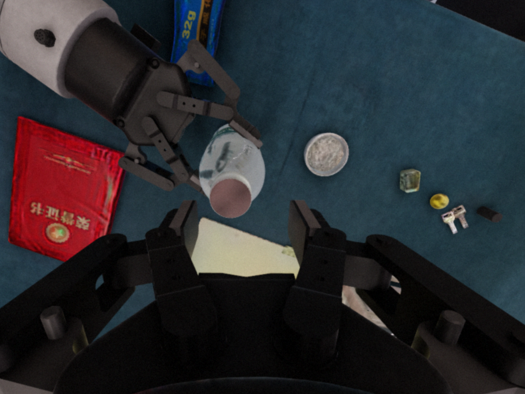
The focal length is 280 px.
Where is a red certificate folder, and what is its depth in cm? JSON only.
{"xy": [46, 164], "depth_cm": 41.0}
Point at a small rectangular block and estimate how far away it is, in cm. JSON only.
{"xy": [407, 182], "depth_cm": 40.2}
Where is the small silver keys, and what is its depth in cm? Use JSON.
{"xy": [453, 230], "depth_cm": 44.8}
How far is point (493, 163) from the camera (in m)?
0.407
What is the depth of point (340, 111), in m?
0.382
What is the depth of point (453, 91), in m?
0.369
